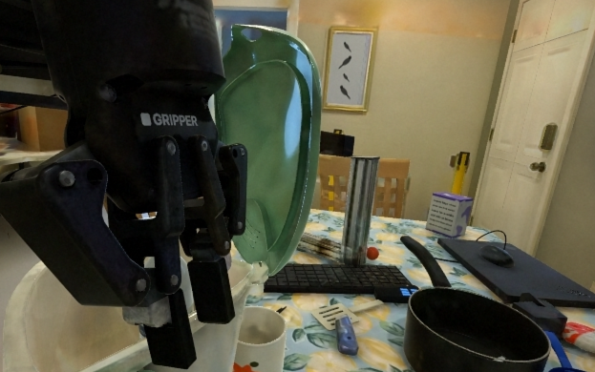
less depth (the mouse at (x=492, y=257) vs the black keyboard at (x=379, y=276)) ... the black keyboard
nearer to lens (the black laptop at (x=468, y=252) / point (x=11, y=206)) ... point (x=11, y=206)
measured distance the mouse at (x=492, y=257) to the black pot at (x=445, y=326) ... 38 centimeters
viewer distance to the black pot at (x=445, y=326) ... 62 centimeters
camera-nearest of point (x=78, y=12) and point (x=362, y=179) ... point (x=78, y=12)
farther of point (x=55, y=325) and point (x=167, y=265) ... point (x=55, y=325)
